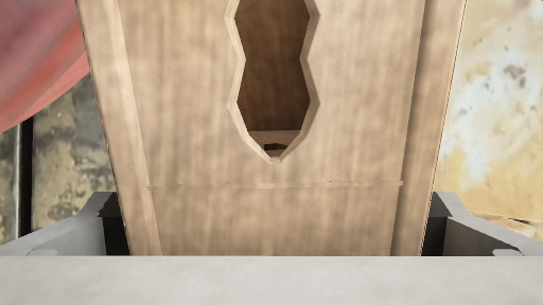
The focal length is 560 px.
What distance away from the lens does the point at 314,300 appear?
84 mm

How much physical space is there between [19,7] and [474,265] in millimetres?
191

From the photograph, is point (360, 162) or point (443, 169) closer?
point (360, 162)

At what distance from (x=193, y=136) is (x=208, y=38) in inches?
0.81

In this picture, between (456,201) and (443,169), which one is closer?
(456,201)

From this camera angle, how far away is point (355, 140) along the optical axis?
118 mm

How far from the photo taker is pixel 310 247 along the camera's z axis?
0.125m

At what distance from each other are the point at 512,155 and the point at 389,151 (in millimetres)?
525

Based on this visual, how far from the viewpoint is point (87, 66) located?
1.537 feet

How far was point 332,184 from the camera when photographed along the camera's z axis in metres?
0.120

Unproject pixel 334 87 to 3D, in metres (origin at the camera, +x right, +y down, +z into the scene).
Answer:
(0.013, -0.013, 0.115)

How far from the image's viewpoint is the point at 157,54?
4.42 inches

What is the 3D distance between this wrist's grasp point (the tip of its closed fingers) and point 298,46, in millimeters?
58

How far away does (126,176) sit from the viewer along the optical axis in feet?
0.389

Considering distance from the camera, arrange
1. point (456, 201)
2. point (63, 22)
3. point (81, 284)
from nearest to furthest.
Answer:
point (81, 284) → point (456, 201) → point (63, 22)

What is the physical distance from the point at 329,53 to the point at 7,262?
0.233 feet

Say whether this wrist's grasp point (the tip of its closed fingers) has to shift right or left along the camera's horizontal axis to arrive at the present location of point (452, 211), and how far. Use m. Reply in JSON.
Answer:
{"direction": "right", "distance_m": 0.042}

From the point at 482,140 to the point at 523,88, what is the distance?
0.070m

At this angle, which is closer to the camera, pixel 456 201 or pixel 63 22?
pixel 456 201

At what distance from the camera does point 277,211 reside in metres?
0.123

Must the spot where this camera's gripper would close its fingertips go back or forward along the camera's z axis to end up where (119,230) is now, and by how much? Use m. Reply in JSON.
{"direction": "back", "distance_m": 0.019}

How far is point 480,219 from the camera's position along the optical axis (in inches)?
5.03

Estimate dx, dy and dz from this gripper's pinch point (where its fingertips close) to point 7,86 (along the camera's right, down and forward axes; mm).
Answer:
(-102, -42, 63)

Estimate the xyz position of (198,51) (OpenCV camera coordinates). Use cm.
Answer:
(-1.5, -2.0, 11.2)

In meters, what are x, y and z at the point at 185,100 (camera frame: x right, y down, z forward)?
(-0.018, -0.011, 0.115)

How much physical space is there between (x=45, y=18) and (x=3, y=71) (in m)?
0.026

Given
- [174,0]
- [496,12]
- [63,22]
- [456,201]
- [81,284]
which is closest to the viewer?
[81,284]
